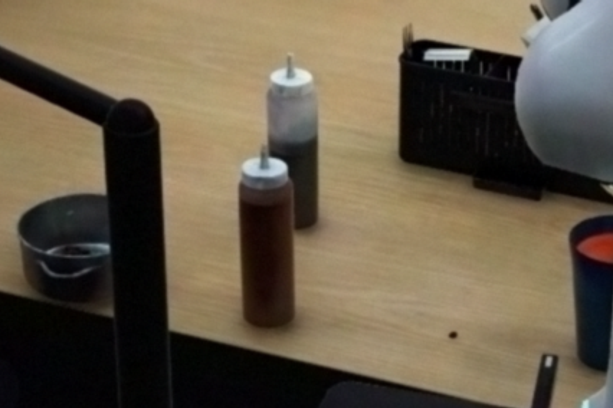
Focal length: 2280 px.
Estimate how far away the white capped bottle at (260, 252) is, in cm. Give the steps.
Actual span ~ 4.8 cm
Endpoints: (240, 253), (294, 252)
Apparent span = sqrt((294 - 240)**2 + (253 - 252)**2) = 54 px
Depth = focal length * actual span / apparent span = 2280 * 4.8 / 54 = 202.7 cm
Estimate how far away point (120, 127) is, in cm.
126.9
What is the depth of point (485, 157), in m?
2.274
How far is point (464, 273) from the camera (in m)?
2.135
